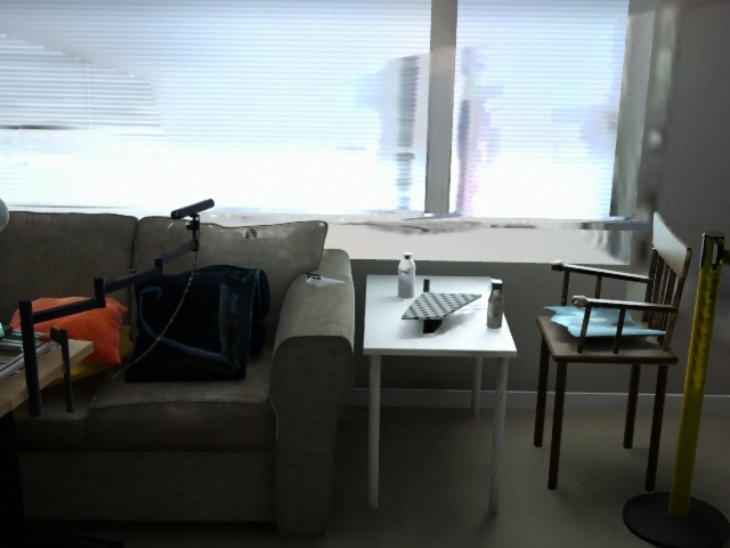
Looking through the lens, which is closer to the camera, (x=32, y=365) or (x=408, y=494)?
(x=32, y=365)

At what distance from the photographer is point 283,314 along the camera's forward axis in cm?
335.1

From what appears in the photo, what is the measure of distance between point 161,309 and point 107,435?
1.438 ft

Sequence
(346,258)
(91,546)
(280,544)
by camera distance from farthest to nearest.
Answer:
1. (346,258)
2. (280,544)
3. (91,546)

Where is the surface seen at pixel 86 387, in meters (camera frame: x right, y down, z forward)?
(-0.939, 0.382, 3.275)

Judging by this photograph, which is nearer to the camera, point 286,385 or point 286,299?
point 286,385

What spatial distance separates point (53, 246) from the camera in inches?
141.37

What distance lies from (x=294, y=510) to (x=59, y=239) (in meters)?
1.34

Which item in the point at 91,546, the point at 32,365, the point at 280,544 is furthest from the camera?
the point at 280,544

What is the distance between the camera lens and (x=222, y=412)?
3.08 metres

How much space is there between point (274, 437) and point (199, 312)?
48.4cm

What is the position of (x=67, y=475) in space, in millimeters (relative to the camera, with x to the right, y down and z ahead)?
(-970, 657, 3176)

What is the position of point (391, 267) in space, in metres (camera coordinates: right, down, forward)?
(0.112, -0.026, 4.065)

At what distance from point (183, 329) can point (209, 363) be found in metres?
0.14

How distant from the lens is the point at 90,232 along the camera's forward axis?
142.61 inches

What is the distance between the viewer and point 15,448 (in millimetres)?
2995

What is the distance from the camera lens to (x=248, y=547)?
10.492ft

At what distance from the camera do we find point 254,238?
142.28 inches

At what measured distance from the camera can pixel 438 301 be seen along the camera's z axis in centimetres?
348.0

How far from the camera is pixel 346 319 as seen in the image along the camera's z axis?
3.15m

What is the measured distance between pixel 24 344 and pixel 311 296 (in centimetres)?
109.6

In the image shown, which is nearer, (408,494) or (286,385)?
(286,385)

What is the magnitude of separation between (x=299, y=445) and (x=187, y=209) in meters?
0.83
